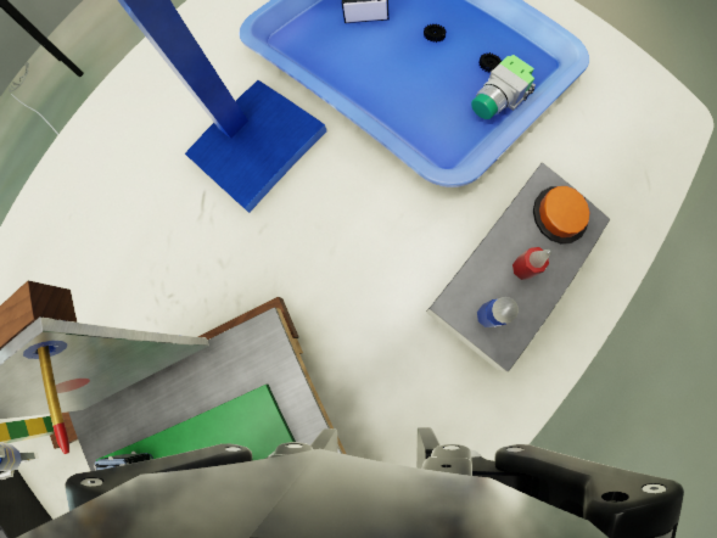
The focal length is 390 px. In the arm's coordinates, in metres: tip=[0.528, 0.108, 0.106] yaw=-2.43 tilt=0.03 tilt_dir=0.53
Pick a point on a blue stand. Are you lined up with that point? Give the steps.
Blue stand: pixel (270, 141)
Where the gripper would land: (387, 404)
Offset right in the picture ≈ -0.096 m
Offset up in the picture ≈ 0.210 m
Picture right, in the arm's axes = (cos(yaw), sin(yaw)) = (cos(-2.43), sin(-2.43)) = (-0.757, -0.653)
Picture up, in the arm's axes = (-sin(yaw), cos(yaw)) = (0.653, -0.757)
Move = offset right × picture right + offset up × picture up = -0.096 × (-0.757, -0.653) + 0.210 × (0.653, -0.757) = (0.210, -0.096) m
Target = tip + move = (0.528, 0.108) + (0.210, -0.096) = (0.738, 0.012) m
Length of the move = √(0.210² + (-0.096)²) = 0.231 m
Lined up (within 0.02 m)? 0.231 ≥ 0.02, so no
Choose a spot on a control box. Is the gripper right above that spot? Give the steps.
Control box: pixel (491, 274)
Where the gripper would land: (387, 404)
Offset right in the picture ≈ 0.072 m
Offset up in the picture ≈ 0.091 m
Picture right, in the arm's axes = (cos(yaw), sin(yaw)) = (cos(-2.43), sin(-2.43)) = (-0.757, -0.653)
Picture up, in the arm's axes = (-sin(yaw), cos(yaw)) = (0.653, -0.757)
Move = offset right × picture right + offset up × picture up = 0.072 × (-0.757, -0.653) + 0.091 × (0.653, -0.757) = (0.005, -0.116) m
Target = tip + move = (0.528, 0.108) + (0.005, -0.116) = (0.533, -0.008) m
Length of the move = √(0.005² + (-0.116)²) = 0.116 m
Lined up (within 0.02 m)? 0.116 ≥ 0.02, so no
